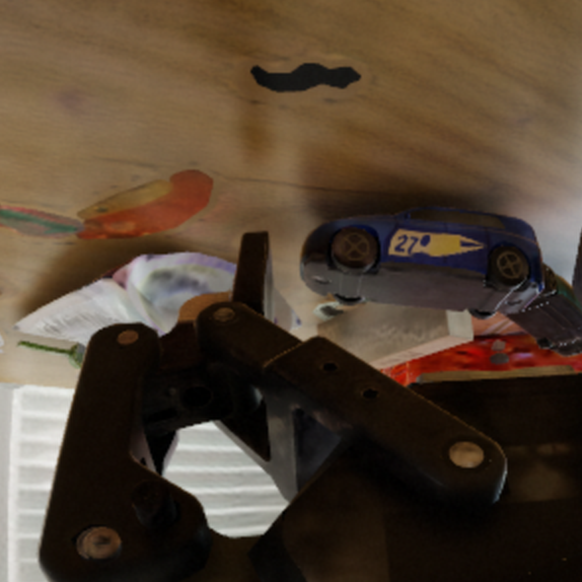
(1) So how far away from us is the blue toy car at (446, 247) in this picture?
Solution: Roughly 15.5 centimeters.
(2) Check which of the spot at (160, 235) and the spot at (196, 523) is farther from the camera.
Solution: The spot at (160, 235).
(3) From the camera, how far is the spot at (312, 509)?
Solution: Roughly 7.8 centimeters.
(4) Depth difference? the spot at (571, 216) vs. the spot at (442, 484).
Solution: Roughly 10.2 centimeters.
